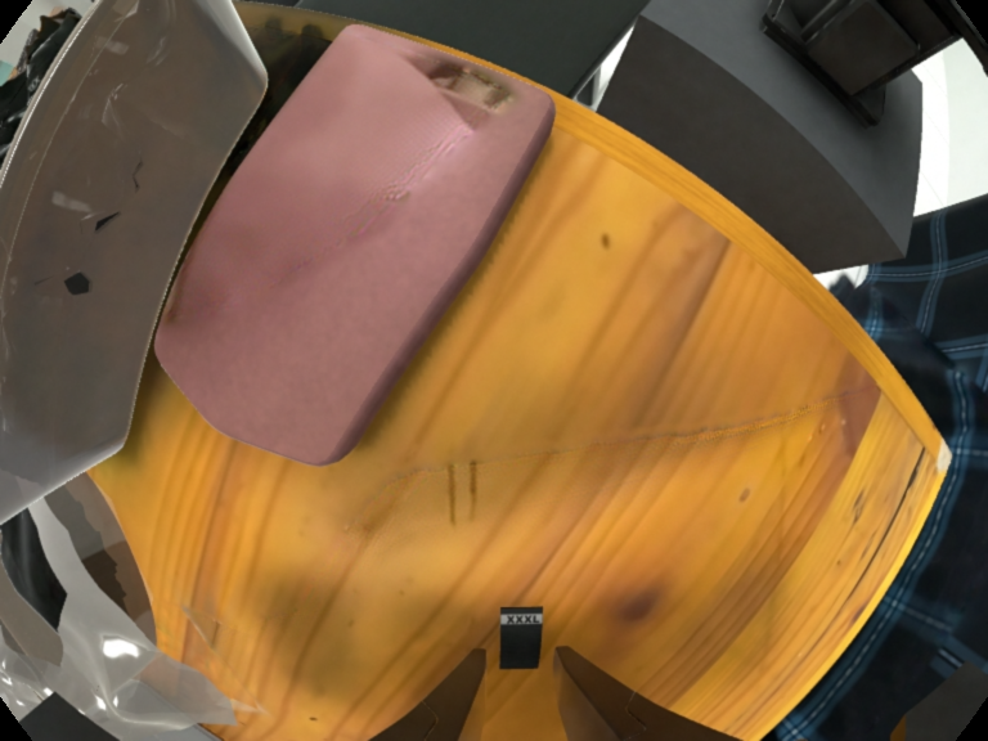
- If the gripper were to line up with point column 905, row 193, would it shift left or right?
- It's right for point column 905, row 193.
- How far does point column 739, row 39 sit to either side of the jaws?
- It comes to 8.2 centimeters right.
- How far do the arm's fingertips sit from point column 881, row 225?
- roughly 20.0 centimeters
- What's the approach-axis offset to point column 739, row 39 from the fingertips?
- Still 0.9 centimeters.
